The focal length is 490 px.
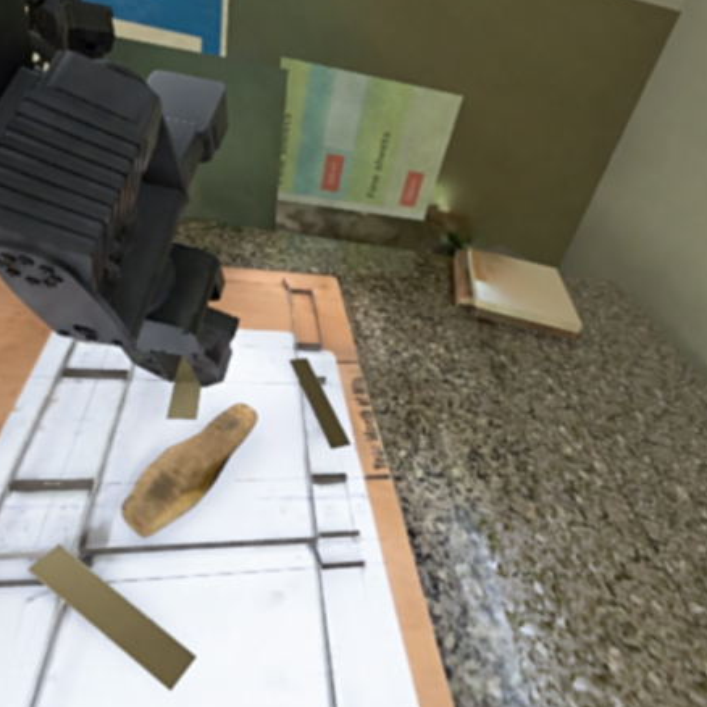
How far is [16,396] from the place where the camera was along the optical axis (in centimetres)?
48.2

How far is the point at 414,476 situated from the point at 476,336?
31.3 centimetres

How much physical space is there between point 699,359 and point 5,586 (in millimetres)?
1102

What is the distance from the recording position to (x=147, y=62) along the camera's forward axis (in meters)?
0.956

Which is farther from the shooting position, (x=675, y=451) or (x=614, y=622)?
(x=675, y=451)

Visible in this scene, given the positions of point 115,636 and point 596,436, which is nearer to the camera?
point 115,636

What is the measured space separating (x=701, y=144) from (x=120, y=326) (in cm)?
121.0

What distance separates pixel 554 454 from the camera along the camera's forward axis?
583 mm

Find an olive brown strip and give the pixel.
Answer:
(129,619)

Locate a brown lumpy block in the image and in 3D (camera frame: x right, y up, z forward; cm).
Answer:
[158, 483], at (-15.8, -10.3, 40.7)

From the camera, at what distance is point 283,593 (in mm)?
385

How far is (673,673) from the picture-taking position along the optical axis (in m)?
0.410

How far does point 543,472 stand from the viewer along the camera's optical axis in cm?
55.7

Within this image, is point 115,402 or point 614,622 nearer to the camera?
point 614,622

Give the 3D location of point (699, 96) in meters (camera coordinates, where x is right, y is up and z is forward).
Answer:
(0.740, 0.556, 1.008)

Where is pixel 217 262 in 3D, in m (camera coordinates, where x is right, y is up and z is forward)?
(-0.084, 0.059, 0.302)

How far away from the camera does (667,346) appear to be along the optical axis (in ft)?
2.785

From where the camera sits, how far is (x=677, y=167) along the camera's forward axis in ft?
3.451

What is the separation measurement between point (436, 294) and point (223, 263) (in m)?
0.359
